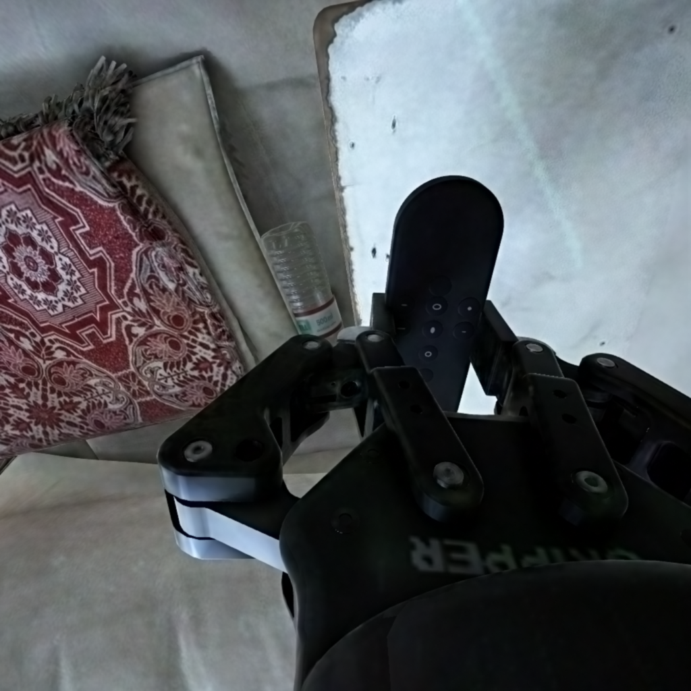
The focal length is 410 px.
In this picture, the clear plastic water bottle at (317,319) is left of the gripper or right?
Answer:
left
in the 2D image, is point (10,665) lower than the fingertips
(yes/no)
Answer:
yes
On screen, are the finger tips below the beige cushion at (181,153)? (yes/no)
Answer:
yes
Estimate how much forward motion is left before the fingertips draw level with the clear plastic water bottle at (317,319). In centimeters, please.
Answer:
29.7 cm
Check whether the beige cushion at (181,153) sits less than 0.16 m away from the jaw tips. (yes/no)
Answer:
no
